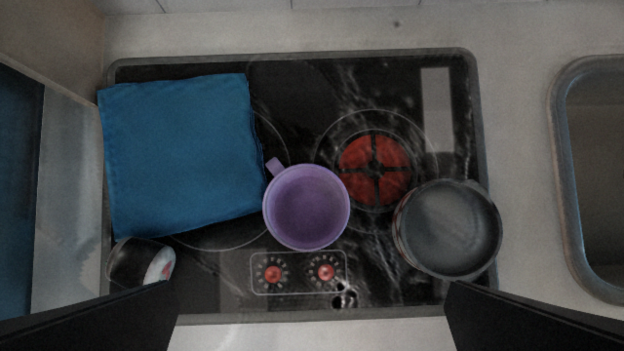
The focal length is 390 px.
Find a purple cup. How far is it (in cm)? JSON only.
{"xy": [296, 209], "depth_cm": 27.6}
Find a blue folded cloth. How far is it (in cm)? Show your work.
Pixel: (153, 139)
Edge pixels: (105, 164), (261, 145)
Size in the image = sqrt((261 - 105)^2 + (164 - 145)^2) = 157 px
True size ≈ 11.1 cm
Depth = focal length * true size / size in the image = 390 * 11.1 / 157 = 27.6 cm
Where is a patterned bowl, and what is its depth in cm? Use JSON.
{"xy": [397, 213], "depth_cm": 26.3}
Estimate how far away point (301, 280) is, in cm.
27.2
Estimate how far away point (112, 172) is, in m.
0.276
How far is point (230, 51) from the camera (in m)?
0.298
